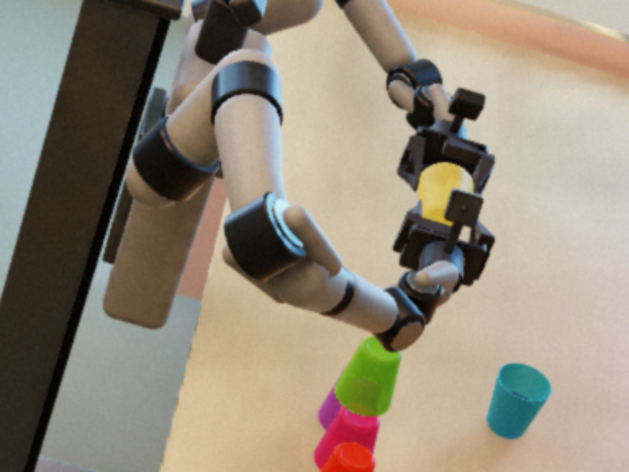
3D distance between the blue plastic cup at pixel <520, 381> and the red plastic cup at pixel <343, 466> ... 0.39 m
depth reading for the red plastic cup at pixel <343, 466> ... 3.03 m
estimated depth of the blue plastic cup at pixel <520, 381> ... 3.32 m
measured depth of the green plastic cup at pixel <371, 382> ... 3.09 m
pixel <215, 45> range from camera ... 3.06 m
estimated 3D distance, pixel <434, 127> to the green plastic cup at pixel <371, 382> ... 0.42 m
estimated depth of pixel <153, 228> ... 3.16 m
